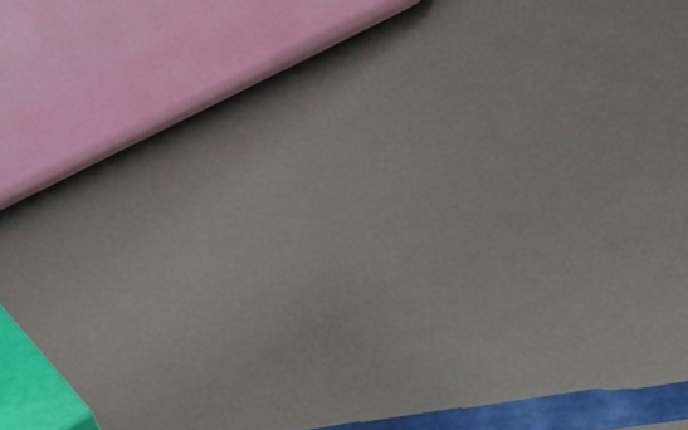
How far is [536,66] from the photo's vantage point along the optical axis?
0.43 metres

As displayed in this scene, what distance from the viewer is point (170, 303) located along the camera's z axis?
39.8 centimetres

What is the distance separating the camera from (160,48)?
0.42 metres

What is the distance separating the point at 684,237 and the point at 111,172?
0.12 meters

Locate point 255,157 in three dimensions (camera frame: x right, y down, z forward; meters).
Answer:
(-0.016, -0.011, 0.426)

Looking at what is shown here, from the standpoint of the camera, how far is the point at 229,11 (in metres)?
0.43

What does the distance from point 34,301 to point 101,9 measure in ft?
0.18

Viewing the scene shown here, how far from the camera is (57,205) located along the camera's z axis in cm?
43.1

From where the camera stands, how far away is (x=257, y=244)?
0.41 meters

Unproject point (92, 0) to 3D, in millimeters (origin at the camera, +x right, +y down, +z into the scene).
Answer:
(-45, -38, 412)

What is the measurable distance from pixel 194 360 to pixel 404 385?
0.04 m

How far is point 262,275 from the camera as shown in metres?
0.40

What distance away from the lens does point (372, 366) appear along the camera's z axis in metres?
0.37

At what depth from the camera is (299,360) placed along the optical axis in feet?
1.24

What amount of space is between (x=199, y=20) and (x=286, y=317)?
0.222ft

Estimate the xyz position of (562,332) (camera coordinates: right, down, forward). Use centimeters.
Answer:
(3.5, 1.9, 36.6)

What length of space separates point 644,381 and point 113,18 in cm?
12.4

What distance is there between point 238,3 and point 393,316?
0.08 metres
